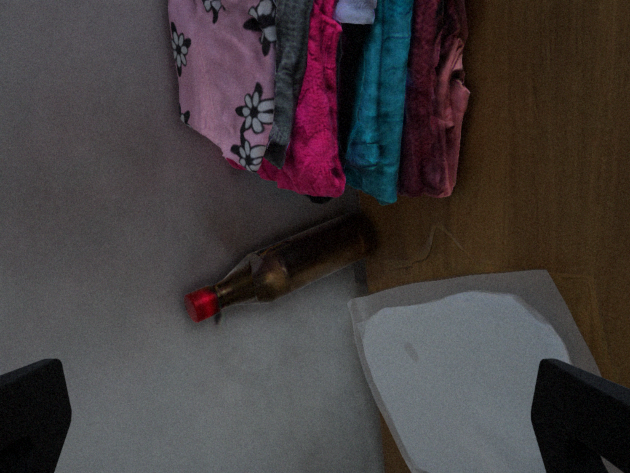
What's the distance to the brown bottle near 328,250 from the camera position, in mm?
roughly 628 mm

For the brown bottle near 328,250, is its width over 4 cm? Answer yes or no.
yes

